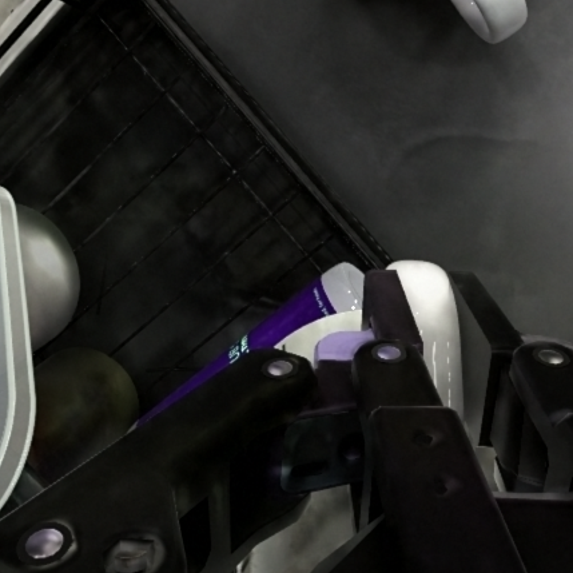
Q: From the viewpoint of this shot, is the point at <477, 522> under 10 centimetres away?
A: Yes
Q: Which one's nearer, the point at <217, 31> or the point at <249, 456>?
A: The point at <249, 456>
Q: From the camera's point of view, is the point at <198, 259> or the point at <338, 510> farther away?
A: The point at <198, 259>
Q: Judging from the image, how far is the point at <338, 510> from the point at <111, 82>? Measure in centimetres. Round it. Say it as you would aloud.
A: Thirty centimetres
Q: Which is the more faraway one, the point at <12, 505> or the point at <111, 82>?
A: The point at <111, 82>
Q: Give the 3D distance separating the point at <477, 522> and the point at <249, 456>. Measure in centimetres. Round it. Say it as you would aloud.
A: Five centimetres
